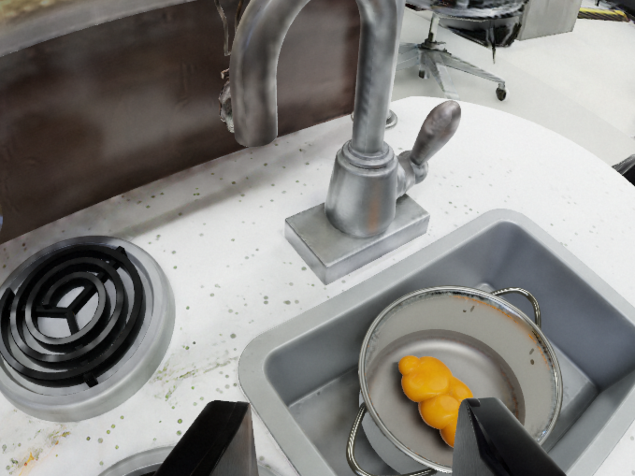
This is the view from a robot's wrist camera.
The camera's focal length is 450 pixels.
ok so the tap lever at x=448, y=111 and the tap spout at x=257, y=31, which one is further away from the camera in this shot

The tap lever.

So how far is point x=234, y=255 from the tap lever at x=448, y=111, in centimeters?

It's about 16.7 cm.

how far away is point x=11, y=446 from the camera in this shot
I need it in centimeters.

Its depth is about 19.6 cm.

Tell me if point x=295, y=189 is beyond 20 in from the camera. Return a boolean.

false

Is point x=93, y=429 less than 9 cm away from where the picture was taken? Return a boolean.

false

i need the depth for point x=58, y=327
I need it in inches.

It's about 9.7 in away.

